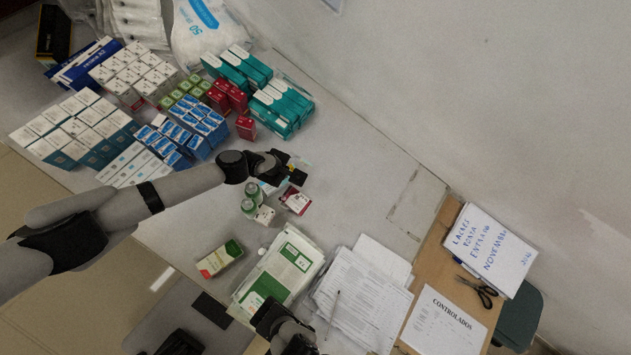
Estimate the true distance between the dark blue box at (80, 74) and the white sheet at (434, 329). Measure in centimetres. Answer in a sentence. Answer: The vector from the dark blue box at (80, 74) to the white sheet at (434, 329) has a length of 137.6 cm.
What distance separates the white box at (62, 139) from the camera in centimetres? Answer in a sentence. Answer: The white box at (62, 139) appears at a camera distance of 73.3 cm.
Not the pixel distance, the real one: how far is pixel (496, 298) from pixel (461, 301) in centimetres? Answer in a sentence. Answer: The estimated distance from pixel (461, 301) to pixel (496, 298) is 16.2 cm.
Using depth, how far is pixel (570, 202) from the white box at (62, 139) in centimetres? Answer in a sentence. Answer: A straight line from pixel (570, 202) to the white box at (62, 139) would be 143.7 cm long.
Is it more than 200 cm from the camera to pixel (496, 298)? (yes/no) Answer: No
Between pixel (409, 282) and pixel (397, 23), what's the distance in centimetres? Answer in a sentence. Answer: Measured point to point, pixel (409, 282) and pixel (397, 23) are 79.3 cm apart.
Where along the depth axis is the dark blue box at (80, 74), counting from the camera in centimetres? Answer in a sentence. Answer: The dark blue box at (80, 74) appears at a camera distance of 80.2 cm.
